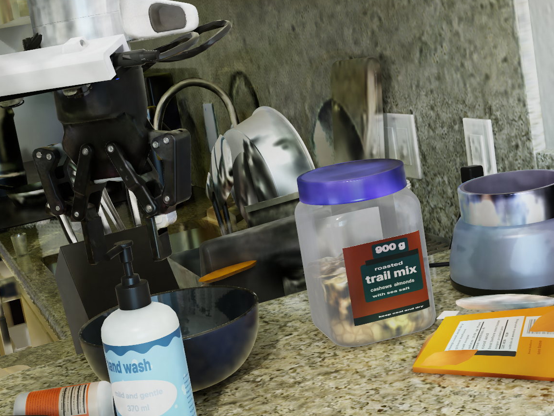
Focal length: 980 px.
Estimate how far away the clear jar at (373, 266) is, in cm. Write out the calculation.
Physical size: about 13.4 cm
Edges: (304, 277), (427, 259)
Size in the image = sqrt((427 - 304)^2 + (277 - 259)^2) = 124 px
Depth = focal length * physical size / size in the image = 980 * 13.4 / 124 = 105.9 cm
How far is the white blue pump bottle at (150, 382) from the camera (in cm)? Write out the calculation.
Physical size: about 6.5 cm
Edges: (112, 390), (189, 375)
Size in the image = sqrt((189 - 112)^2 + (390 - 375)^2) = 78 px
Depth = focal length * physical size / size in the image = 980 * 6.5 / 78 = 81.7 cm
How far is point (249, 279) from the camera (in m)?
1.375
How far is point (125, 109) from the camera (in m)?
0.775
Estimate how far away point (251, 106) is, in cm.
229.0
